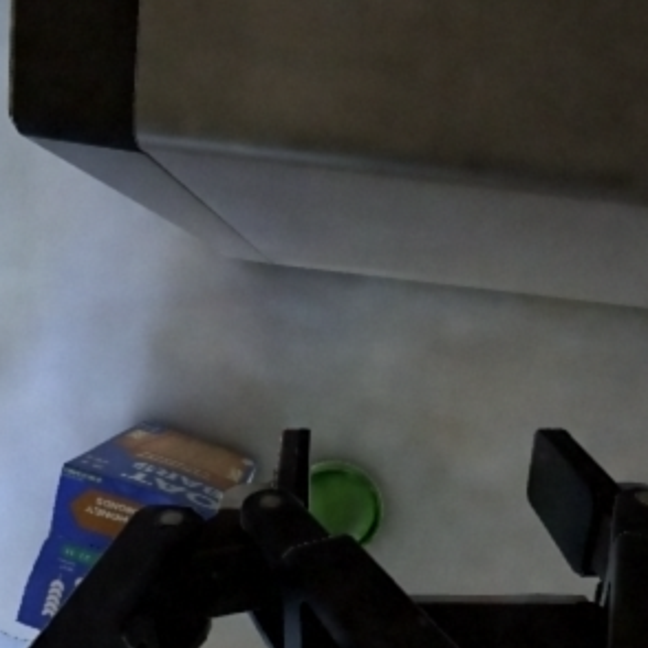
**How far from the camera would you say the point at (184, 492) is in centimetres?**
32.1 centimeters

**I'd like to know the distance between the point at (629, 311) and the point at (142, 281). [centimetres]**
32.9 centimeters

**distance from camera to the point at (142, 281) in centimetres?**
44.3 centimeters

**From where this photo was taken, how far away is the point at (415, 519) in centimetres?**
44.1 centimeters

**What's the 3D distance the point at (530, 144) to the point at (380, 587) in centimetres?**
9.4 centimeters

**How much further away from here is the point at (629, 311) than the point at (380, 587) in centimetres?**
35.3 centimeters

**From the point at (415, 519), how far is the point at (411, 106) in centimetres?**
35.9 centimeters

